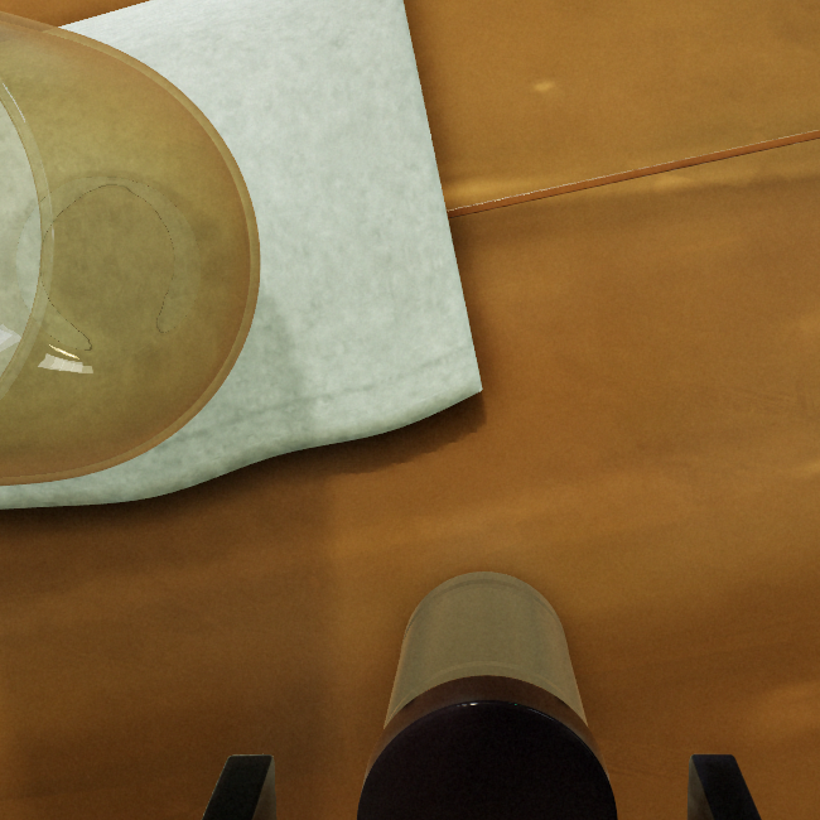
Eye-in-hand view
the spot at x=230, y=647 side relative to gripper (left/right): Left
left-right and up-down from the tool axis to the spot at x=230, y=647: 6.4 centimeters left, 2.0 centimeters down
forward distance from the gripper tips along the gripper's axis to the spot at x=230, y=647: 8.1 centimeters
